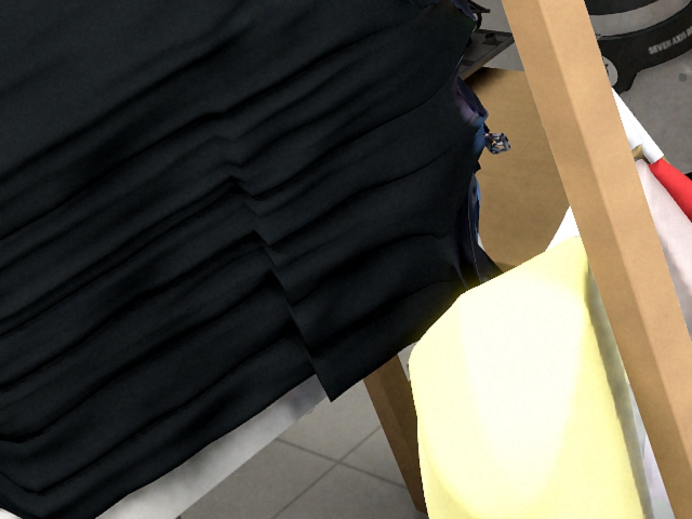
distance camera pixel x=60, y=134
a. 41.9 cm
b. 60.1 cm
c. 123.8 cm
d. 86.3 cm
Answer: c
Camera-to-pixel x=2, y=375 range?
a. 126.7 cm
b. 449.9 cm
c. 238.8 cm
Answer: a
Looking at this photo, what's the depth of pixel x=471, y=449?
a. 99.0 cm
b. 57.9 cm
Answer: a
